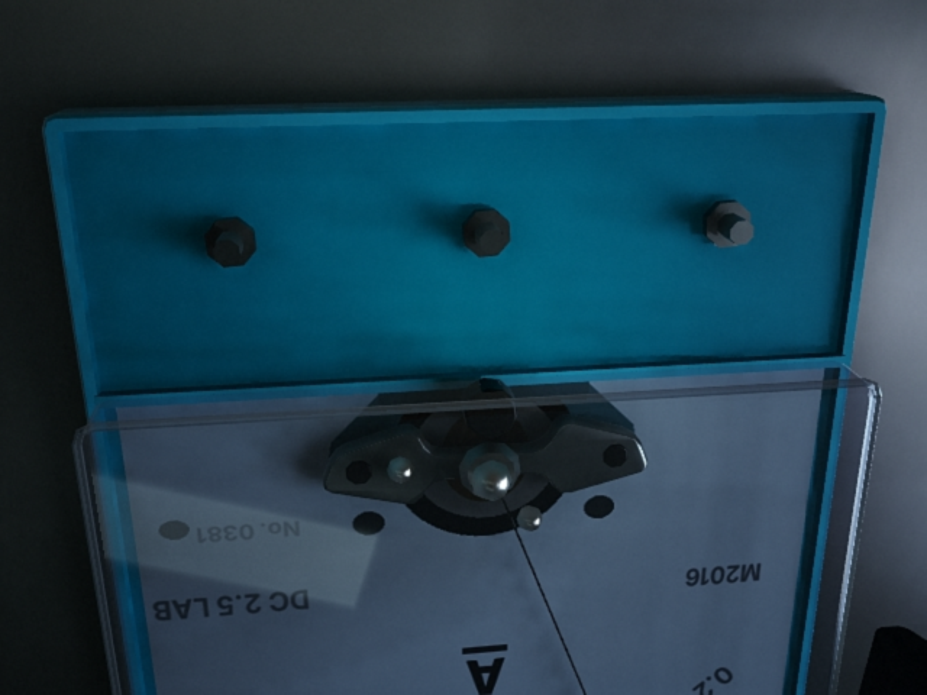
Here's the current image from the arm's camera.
Operator: What's the left/right, up/down, in/out move that gets the jaws onto pixel (191, 183)? A rough figure will do.
Robot: left 0.03 m, then up 0.05 m, then forward 0.02 m
Operator: gripper has to go right for pixel (171, 248)? True or false?
Robot: false
Operator: Shift the hand to face pixel (196, 154): how much over and up or down? A rough figure will do.
Robot: left 0.02 m, then up 0.05 m
